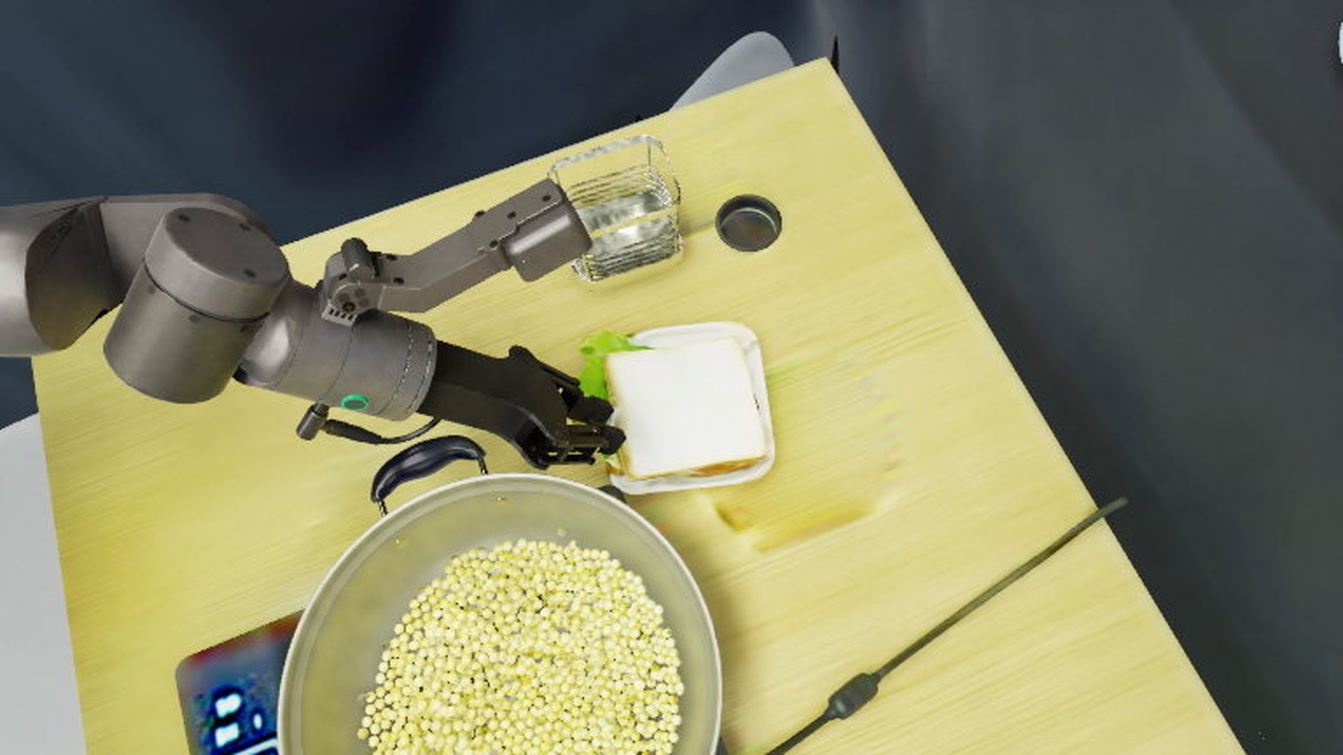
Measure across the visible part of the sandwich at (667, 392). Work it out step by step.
Physical size ≈ 10.9 cm
Endpoints: (658, 347), (685, 476)
Size in pixels = √((685 − 658)² + (476 − 347)²) = 132 px
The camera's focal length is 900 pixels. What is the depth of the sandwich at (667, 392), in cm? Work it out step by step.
Depth = focal length × physical size ÷ size in pixels = 900 × 10.9 ÷ 132 = 74.3 cm
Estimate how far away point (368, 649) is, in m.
0.637
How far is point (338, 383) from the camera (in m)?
0.458
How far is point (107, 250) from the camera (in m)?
0.445
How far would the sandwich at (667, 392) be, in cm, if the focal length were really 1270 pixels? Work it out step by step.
Depth = focal length × physical size ÷ size in pixels = 1270 × 10.9 ÷ 132 = 104.9 cm
